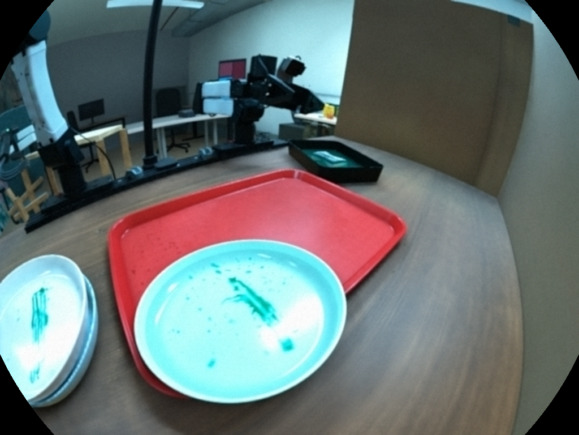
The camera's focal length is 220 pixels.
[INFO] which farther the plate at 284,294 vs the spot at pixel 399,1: the spot at pixel 399,1
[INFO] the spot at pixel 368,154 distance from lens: 30.3 inches
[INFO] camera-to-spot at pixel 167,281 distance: 8.0 inches
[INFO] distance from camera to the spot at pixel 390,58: 26.3 inches
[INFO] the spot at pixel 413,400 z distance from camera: 4.8 inches
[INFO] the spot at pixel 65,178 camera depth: 11.2 inches
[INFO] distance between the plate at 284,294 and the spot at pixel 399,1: 42.9 inches
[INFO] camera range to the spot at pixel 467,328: 7.0 inches
